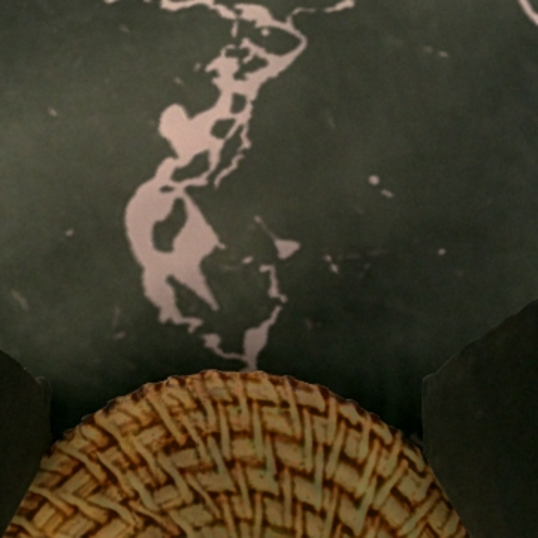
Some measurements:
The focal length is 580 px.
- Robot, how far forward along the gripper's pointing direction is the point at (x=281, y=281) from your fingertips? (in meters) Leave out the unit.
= 0.013
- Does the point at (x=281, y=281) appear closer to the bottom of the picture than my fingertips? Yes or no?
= no
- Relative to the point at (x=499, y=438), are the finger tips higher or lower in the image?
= higher
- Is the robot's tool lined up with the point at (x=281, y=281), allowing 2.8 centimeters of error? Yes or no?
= yes
